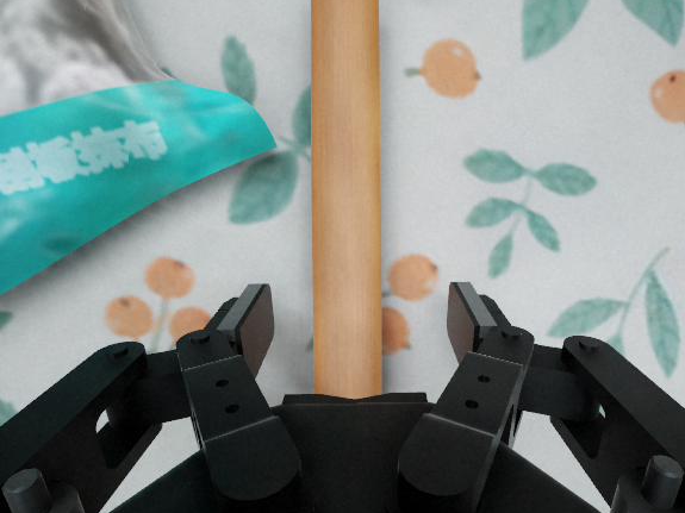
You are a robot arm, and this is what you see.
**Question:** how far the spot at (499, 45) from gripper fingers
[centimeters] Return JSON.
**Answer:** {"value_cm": 12.6}

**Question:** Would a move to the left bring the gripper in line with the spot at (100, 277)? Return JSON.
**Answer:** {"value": true}

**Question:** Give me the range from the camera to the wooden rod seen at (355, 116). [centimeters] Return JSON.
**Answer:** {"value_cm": 15.3}

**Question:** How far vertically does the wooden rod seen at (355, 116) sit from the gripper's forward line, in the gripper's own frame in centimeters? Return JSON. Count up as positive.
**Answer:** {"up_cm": 6.6}

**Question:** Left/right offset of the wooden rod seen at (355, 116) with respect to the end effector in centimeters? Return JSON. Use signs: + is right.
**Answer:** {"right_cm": -0.1}

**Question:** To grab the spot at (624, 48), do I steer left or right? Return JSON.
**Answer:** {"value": "right"}

